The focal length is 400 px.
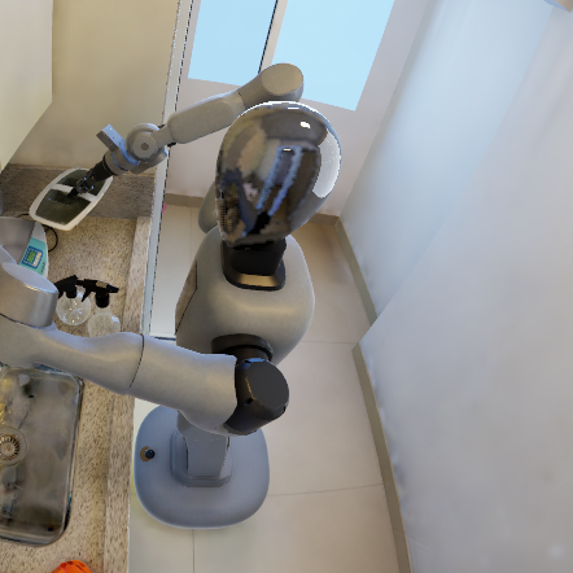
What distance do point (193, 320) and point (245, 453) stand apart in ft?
3.49

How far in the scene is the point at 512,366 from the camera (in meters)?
1.29

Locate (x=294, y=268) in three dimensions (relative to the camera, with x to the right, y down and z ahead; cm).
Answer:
(1.5, -3.1, 70.0)

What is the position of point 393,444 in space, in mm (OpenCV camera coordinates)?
(574, 800, 1902)

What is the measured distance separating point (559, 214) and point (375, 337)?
127.9 centimetres

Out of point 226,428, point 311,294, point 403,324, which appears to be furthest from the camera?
point 403,324

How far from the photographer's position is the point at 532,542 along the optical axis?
3.280 feet

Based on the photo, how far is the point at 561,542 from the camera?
891 mm

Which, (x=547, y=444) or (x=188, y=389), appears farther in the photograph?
(x=547, y=444)

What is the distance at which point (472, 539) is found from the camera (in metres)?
1.25

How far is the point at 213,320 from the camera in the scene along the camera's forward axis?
2.027 ft

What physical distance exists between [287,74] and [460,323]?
1238 mm

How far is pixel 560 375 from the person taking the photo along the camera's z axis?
1.08m

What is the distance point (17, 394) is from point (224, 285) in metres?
0.80

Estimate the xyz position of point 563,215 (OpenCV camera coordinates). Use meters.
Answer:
(0.949, -0.220, 1.115)

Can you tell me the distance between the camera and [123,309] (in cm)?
105.0

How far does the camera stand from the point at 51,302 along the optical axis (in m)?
0.41

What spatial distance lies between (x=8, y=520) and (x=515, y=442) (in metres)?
1.59

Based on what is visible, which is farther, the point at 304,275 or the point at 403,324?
the point at 403,324

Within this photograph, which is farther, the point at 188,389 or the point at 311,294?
the point at 311,294

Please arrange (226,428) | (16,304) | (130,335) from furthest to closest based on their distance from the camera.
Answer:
(226,428), (130,335), (16,304)

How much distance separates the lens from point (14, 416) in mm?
888

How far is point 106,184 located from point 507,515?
1.75 metres
